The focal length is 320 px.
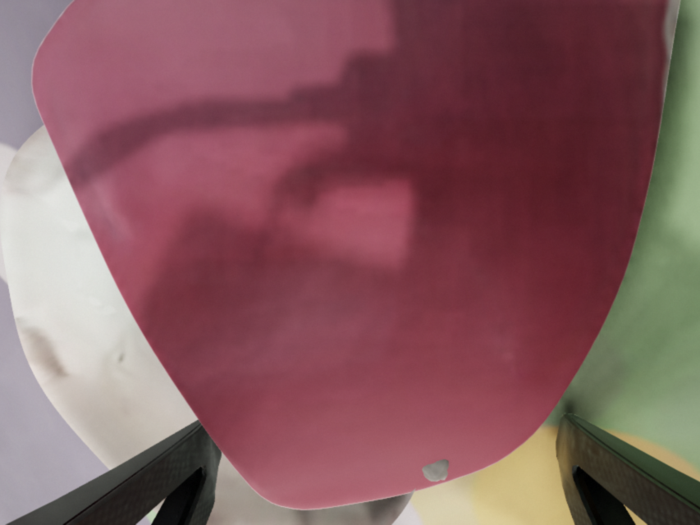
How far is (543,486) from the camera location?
0.308ft

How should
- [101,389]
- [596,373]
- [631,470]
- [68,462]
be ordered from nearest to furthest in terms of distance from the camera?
1. [631,470]
2. [596,373]
3. [101,389]
4. [68,462]

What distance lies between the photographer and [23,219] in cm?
11.1

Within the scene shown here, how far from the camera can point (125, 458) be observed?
0.451 ft

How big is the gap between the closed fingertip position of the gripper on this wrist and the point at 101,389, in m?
0.124

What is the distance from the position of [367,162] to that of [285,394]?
2.12 inches

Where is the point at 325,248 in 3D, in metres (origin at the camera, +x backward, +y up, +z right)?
(-0.067, 0.003, -0.005)

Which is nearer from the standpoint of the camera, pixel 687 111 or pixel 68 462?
pixel 687 111

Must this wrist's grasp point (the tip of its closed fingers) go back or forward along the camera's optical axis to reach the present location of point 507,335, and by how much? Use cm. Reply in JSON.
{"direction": "back", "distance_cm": 2.4}

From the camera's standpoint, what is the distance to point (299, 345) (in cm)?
7.0

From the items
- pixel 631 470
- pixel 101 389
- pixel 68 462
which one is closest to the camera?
pixel 631 470

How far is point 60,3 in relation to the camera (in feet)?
0.350

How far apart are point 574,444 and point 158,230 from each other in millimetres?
111

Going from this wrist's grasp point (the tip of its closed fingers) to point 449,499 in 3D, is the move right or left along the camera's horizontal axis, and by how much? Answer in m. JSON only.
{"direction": "right", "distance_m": 0.025}

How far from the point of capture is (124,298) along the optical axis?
0.241 feet

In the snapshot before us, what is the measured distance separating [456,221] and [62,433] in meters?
0.241

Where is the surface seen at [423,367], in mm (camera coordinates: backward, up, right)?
(-68, -23, 16)

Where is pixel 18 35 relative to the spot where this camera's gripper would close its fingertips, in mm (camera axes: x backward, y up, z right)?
(-29, 125, -121)

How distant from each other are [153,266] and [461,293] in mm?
66

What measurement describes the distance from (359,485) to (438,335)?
0.151ft

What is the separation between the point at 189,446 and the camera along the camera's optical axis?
0.079 meters

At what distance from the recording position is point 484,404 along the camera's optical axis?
0.224ft

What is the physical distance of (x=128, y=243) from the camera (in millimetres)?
73

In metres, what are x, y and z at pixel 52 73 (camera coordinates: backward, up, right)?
(-0.071, 0.039, -0.061)

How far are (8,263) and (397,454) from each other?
0.455ft

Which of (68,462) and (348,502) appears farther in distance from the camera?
(68,462)

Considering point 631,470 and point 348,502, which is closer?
point 631,470
